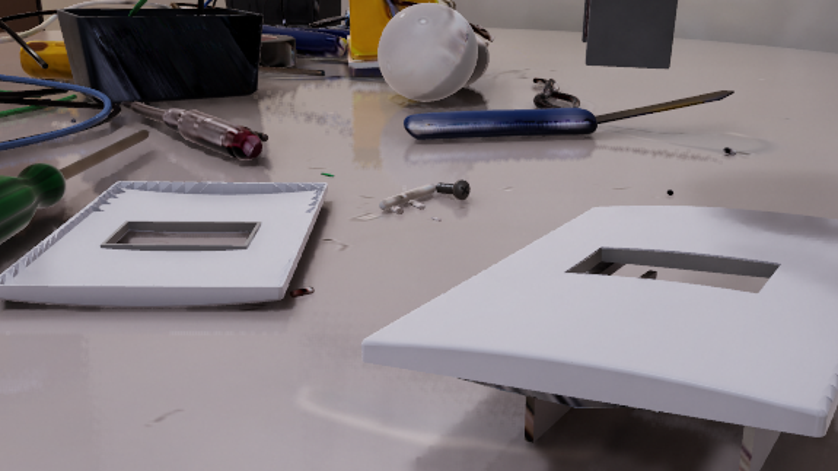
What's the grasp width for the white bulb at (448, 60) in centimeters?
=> 5.8
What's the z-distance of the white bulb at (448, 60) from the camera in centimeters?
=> 56.8
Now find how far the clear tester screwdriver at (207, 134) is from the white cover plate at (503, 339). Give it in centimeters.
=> 32.4
